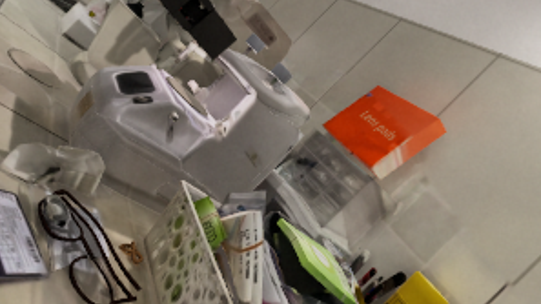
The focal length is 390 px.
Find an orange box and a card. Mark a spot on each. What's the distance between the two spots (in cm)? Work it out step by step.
Orange box: at (387, 124), depth ≈ 72.5 cm
Card: at (0, 219), depth ≈ 28.8 cm
Gap in the image plane ≈ 39.3 cm
Depth gap = 72.5 - 28.8 = 43.7 cm
Distance = √(gap in the image plane² + depth gap²) = √(39.3² + 43.7²) = 58.8 cm
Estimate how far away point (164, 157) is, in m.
0.470
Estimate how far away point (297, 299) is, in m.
0.371
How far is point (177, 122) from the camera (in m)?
0.474
